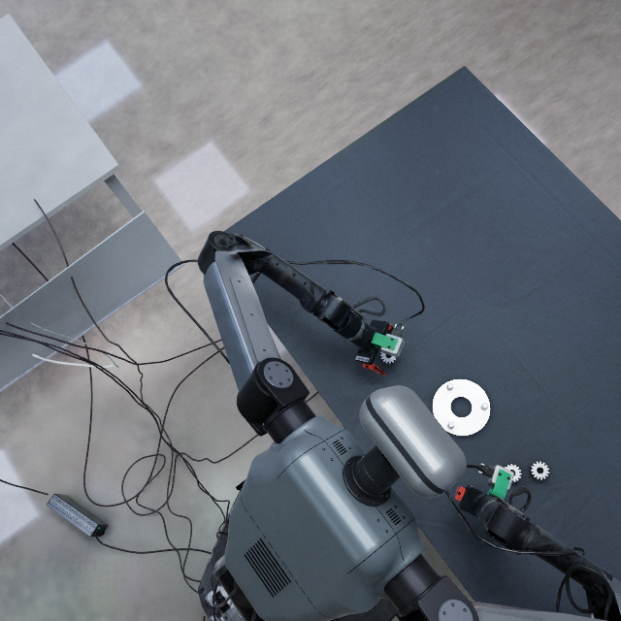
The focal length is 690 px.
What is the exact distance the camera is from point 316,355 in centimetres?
176.5

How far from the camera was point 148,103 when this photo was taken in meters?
3.117

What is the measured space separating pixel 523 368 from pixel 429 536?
46.4cm

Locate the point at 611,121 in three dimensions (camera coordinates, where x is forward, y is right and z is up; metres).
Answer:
(2.856, 1.239, 0.776)

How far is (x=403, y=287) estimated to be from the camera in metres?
1.795

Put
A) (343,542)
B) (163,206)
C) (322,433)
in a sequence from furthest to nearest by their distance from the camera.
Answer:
(163,206) > (322,433) > (343,542)

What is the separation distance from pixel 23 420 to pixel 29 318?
79.6 centimetres

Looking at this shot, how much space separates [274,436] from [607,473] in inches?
33.39

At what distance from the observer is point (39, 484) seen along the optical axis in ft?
8.695

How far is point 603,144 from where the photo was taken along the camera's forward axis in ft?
9.287

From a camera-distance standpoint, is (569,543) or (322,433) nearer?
(322,433)

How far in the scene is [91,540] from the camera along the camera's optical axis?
2.567 m

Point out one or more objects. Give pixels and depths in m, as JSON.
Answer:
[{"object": "silver carrier", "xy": [470, 425], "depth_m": 1.666}, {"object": "charger", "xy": [88, 520], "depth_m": 2.496}]

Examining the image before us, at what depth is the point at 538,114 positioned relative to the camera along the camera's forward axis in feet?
9.519

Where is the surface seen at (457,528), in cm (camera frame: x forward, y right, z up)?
(160.8, 34.0, -50.4)

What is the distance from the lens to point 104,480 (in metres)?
2.629

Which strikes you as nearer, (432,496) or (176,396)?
(432,496)

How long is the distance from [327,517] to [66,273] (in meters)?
1.234
